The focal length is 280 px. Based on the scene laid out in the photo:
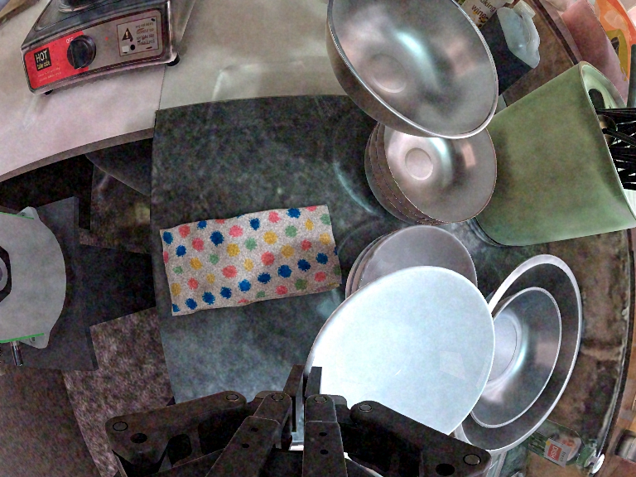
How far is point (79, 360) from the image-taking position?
24.6 cm

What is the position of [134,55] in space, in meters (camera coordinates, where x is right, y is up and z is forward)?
(-0.253, 0.253, 0.272)

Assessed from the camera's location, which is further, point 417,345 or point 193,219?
point 193,219

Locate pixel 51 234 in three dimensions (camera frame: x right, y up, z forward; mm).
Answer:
(-331, 5, 239)

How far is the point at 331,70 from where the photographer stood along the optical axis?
36.1 cm

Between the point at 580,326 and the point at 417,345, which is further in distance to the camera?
the point at 580,326

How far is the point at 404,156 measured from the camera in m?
0.312

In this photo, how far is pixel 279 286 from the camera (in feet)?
1.010

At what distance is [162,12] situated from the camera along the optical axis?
240 mm

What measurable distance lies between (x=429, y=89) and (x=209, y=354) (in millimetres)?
361

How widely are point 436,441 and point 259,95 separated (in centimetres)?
39.1

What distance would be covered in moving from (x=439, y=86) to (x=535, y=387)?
17.60 inches

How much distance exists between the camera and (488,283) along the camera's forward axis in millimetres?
361

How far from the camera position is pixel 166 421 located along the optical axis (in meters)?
0.074

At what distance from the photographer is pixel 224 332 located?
0.297 m

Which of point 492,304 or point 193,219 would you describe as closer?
point 492,304

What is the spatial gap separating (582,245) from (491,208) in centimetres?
20.1
